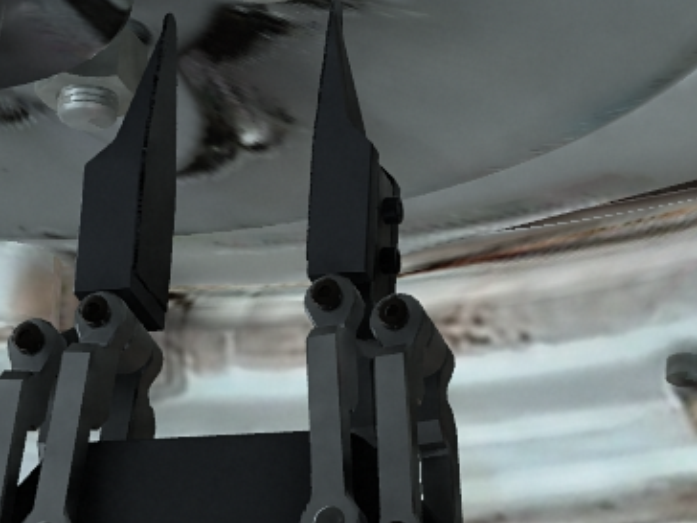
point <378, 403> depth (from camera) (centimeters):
67.9
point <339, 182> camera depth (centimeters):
70.8
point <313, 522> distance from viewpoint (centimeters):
67.3
